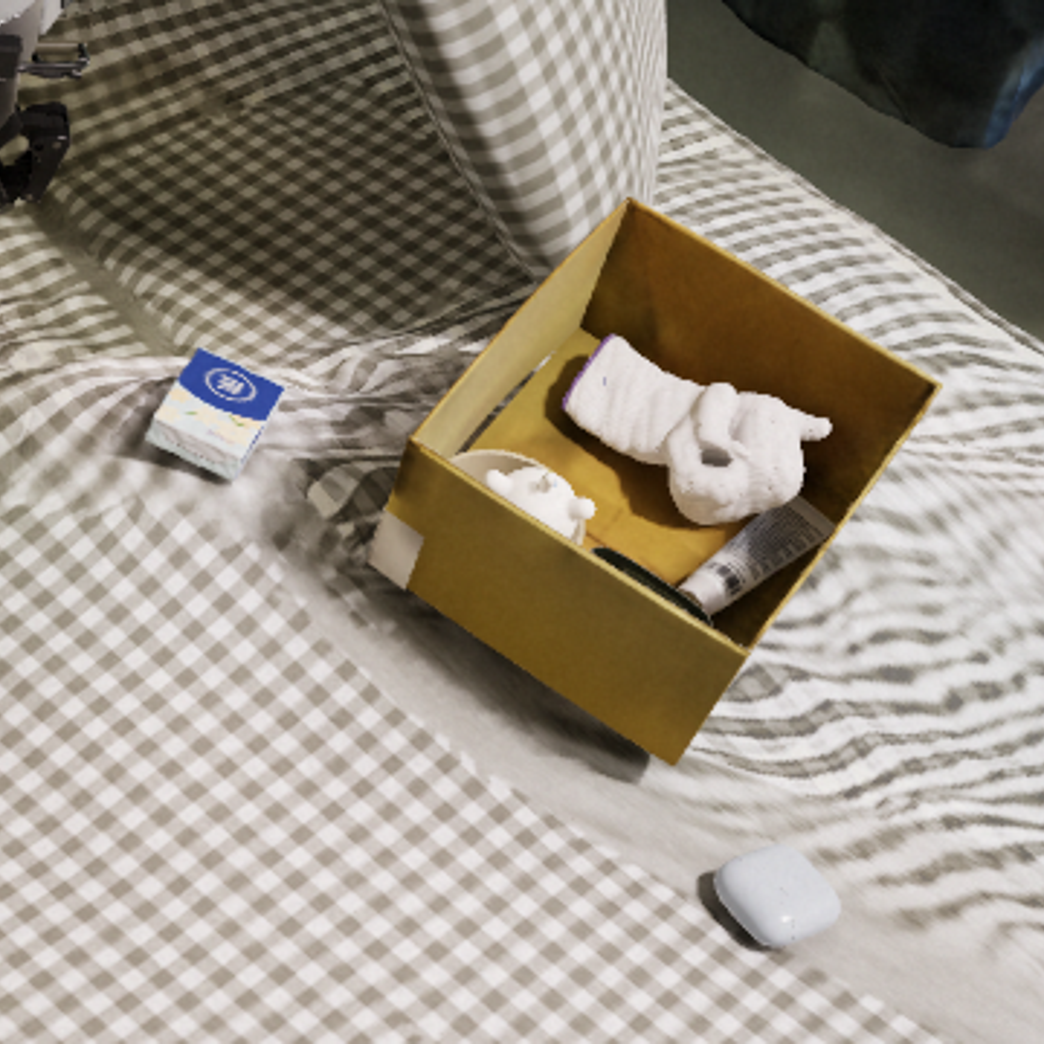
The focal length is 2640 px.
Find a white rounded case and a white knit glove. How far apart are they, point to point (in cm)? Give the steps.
White rounded case: at (784, 909), depth ≈ 122.7 cm
White knit glove: at (720, 442), depth ≈ 134.3 cm
Difference across the image ≈ 22.1 cm
Depth difference = 134.3 − 122.7 = 11.6 cm
Straight-line distance = √(difference across the image² + depth difference²) = √(22.1² + 11.6²) = 25.0 cm
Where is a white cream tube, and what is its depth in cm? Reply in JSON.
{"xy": [801, 532], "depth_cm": 137.9}
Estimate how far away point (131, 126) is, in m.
1.75
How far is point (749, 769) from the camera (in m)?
1.33
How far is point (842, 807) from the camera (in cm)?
131.9
